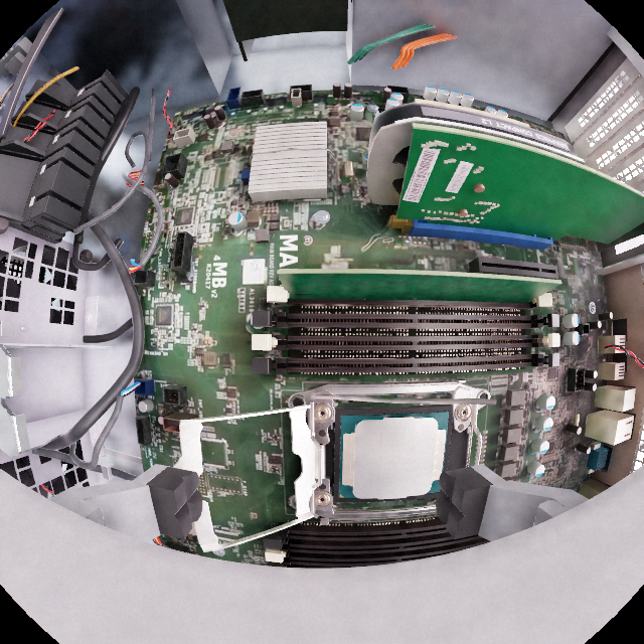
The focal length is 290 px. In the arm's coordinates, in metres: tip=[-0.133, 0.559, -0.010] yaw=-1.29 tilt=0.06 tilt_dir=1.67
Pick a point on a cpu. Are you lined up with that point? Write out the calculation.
Cpu: pixel (407, 470)
Where the gripper would land: (325, 443)
Offset right in the image ≈ 0.040 m
Offset up in the image ≈ -0.014 m
Image right, in the arm's axes = (cos(yaw), sin(yaw)) = (cos(-1.29), sin(-1.29)) = (0.277, -0.961)
Image up, in the arm's axes = (-sin(yaw), cos(yaw)) = (0.961, 0.277)
Move = offset right × image right + offset up × image up = 0.040 × (0.277, -0.961) + (-0.014) × (0.961, 0.277) = (-0.002, -0.042) m
Target = tip + move = (-0.133, 0.559) + (-0.002, -0.042) = (-0.135, 0.517) m
Length of the move = √((-0.002)² + (-0.042)²) = 0.042 m
Lined up (within 0.02 m)? 0.042 ≥ 0.02, so no
